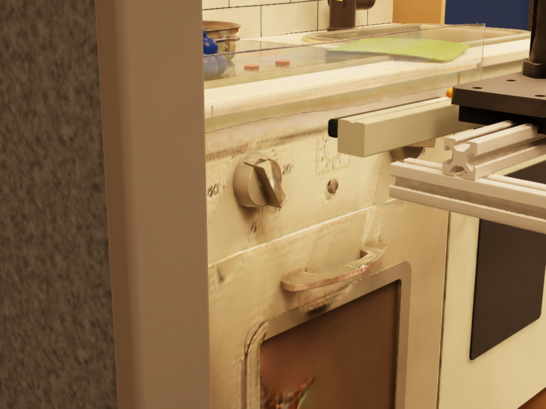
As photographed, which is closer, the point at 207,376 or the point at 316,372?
the point at 207,376

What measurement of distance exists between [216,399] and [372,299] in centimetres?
19.4

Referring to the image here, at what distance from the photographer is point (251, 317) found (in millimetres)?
649

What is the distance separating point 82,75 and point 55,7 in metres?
0.03

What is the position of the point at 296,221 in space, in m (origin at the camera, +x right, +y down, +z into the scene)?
(0.018, 0.013, 0.670)

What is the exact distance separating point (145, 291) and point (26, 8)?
0.440ft

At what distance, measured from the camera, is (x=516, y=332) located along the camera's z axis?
3.292 ft

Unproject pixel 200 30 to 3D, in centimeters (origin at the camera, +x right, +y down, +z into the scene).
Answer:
(-3.0, -7.3, 35.9)

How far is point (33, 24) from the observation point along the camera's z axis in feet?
1.23

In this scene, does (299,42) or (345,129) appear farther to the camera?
(299,42)

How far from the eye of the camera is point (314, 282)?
26.11 inches

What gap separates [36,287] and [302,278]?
0.930 feet

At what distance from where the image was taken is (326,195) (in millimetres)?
691

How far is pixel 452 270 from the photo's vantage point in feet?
2.84

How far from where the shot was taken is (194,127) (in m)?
0.37

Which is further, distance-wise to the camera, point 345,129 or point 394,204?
point 394,204

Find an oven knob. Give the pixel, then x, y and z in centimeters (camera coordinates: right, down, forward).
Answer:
(251, 178), at (-1.5, -1.8, 60.3)

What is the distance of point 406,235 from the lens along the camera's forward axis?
0.78 meters
